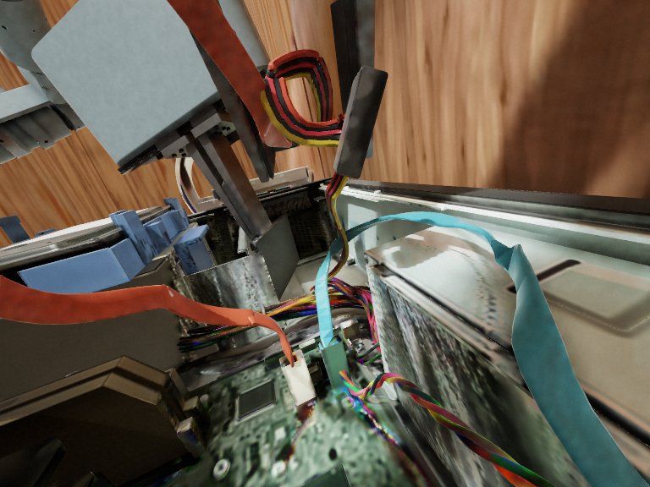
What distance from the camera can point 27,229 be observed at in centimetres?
117.7

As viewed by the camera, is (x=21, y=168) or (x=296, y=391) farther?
(x=21, y=168)

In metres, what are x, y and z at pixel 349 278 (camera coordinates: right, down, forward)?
(0.027, 0.039, 0.260)

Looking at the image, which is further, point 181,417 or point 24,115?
point 24,115

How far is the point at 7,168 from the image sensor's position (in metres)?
1.094

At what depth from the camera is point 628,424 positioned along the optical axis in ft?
0.113

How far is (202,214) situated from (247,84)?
0.257 metres

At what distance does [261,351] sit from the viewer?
0.611 ft

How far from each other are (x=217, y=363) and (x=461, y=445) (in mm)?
171

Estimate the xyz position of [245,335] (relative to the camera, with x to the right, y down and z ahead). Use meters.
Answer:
(-0.068, 0.078, 0.197)

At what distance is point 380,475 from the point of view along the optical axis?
0.095 m

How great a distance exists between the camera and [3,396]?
15.7 centimetres

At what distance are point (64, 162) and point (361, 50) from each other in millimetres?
1715

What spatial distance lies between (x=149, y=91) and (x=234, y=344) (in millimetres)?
202

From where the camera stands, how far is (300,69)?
0.082 m

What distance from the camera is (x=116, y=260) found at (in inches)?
4.79

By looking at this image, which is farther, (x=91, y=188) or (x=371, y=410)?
(x=91, y=188)
